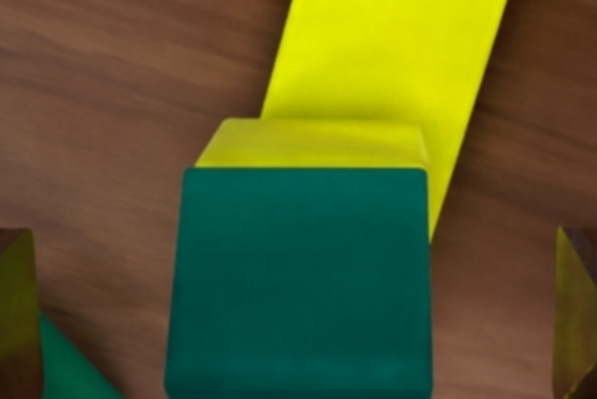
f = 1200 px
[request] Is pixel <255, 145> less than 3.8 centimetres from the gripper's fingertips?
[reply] yes
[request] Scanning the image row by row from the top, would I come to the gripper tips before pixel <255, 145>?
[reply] no
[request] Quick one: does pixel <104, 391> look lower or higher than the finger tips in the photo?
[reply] lower
